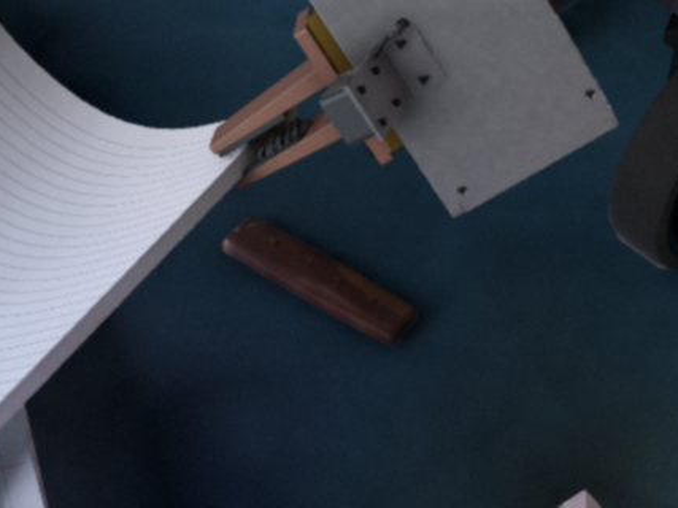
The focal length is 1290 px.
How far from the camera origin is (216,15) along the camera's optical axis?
4.026ft

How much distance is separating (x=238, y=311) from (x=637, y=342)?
0.296 metres

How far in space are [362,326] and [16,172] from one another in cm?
37.1

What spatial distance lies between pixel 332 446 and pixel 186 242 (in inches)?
8.95

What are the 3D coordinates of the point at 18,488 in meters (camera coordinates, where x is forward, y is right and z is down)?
(0.754, -0.186, 0.136)

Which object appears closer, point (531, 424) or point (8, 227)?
point (8, 227)

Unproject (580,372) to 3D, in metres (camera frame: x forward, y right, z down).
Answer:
(0.929, 0.174, 0.085)

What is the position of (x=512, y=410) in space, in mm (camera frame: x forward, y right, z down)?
(906, 121, 110)

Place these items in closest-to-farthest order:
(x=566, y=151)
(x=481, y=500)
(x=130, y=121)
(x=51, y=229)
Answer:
(x=566, y=151), (x=51, y=229), (x=481, y=500), (x=130, y=121)

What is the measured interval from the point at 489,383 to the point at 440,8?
44.1cm

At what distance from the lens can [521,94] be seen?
1.790 feet

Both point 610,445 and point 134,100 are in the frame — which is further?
point 134,100

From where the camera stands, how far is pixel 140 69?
1171 millimetres

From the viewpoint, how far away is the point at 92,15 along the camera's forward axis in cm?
122.7

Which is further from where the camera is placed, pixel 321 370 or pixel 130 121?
pixel 130 121

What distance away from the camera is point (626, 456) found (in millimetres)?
878

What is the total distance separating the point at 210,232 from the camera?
1.028 m

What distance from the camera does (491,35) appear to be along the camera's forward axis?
0.535 metres

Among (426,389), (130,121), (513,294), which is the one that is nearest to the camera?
(426,389)

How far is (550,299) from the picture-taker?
3.206 feet

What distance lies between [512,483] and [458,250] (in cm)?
21.8

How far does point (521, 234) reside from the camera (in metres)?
1.025

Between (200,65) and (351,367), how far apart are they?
1.226ft
